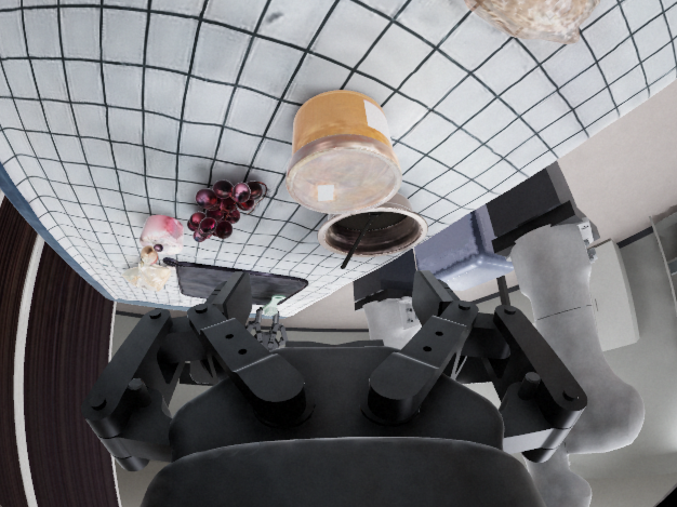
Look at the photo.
1. From where this photo was taken, how far away is the plastic jar seen at (344, 119) (inches)? Number only.
7.3
2. I'd like the distance from the camera to the pink cake seen at (159, 227). Report lengths in inches. Number only.
13.4
3. How far off is the surface at (156, 272) from whoever took this picture (inches)? Number only.
19.9
4. Which of these is closer to the viewer: the surface at (52, 373) or the surface at (353, 343)?
surface at (353, 343)
